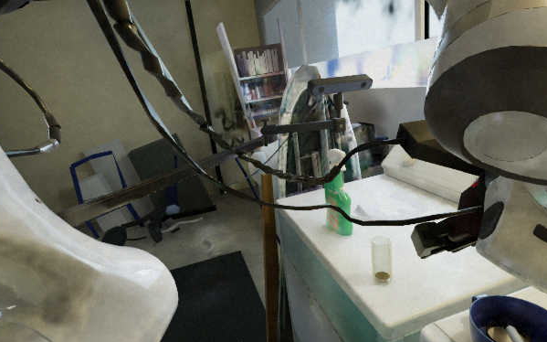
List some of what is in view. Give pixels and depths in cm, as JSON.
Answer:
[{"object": "paper towel sheet", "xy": [367, 213], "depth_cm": 101.6}, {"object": "clear container", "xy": [381, 265], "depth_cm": 67.1}]

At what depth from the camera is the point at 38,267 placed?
0.671 ft

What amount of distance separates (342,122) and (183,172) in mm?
432

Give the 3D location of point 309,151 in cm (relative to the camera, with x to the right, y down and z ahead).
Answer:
(15.8, -8.6, 133.5)

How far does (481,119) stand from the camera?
166 mm

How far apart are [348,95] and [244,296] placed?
163.9 cm

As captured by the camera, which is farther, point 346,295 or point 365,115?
point 365,115

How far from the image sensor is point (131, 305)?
0.800ft

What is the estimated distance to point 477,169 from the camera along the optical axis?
28.3 cm

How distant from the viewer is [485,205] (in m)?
0.252

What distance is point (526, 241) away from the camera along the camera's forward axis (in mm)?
214

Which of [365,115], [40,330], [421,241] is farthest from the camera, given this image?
[365,115]

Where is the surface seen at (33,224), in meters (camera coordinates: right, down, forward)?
(-0.159, 0.035, 0.206)

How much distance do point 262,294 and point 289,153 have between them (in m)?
1.270

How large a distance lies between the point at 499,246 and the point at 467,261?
1.982 ft

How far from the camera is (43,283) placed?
0.208 m

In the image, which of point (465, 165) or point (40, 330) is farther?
point (465, 165)

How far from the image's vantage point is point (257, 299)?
209.9cm
